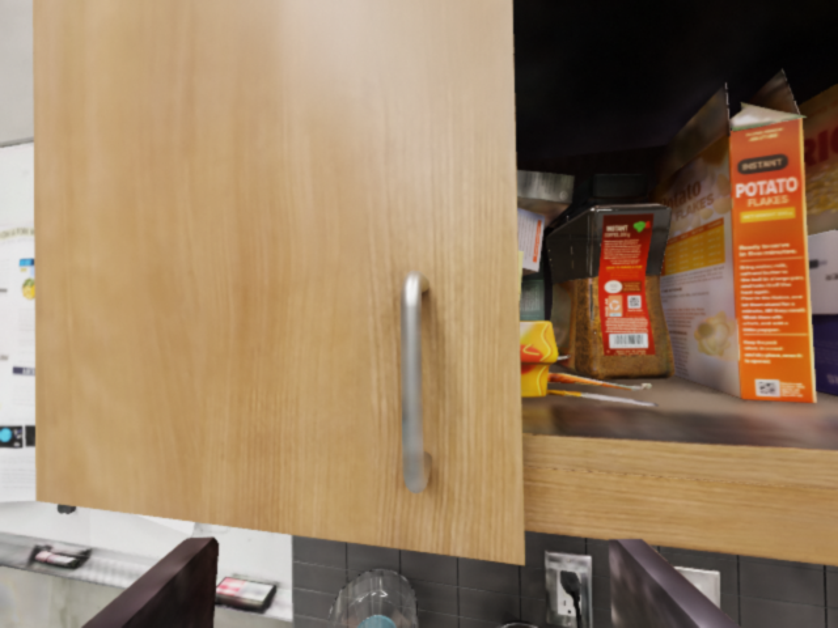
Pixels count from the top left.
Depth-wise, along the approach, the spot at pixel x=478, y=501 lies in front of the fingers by 7 centimeters.
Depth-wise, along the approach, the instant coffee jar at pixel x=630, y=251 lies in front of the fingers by 21 centimeters.
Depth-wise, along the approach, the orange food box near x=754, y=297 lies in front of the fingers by 14 centimeters.
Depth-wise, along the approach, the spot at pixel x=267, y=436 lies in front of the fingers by 9 centimeters.
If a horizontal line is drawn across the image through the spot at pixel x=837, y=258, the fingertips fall below it.
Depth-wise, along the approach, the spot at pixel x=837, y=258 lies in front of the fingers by 13 centimeters.
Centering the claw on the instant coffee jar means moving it 23 centimeters to the right and 15 centimeters up.
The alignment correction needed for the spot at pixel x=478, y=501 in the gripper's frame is 3 centimeters to the right and 3 centimeters down.
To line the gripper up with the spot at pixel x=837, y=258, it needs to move 33 centimeters to the right.
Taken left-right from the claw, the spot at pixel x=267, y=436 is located 9 centimeters to the left.
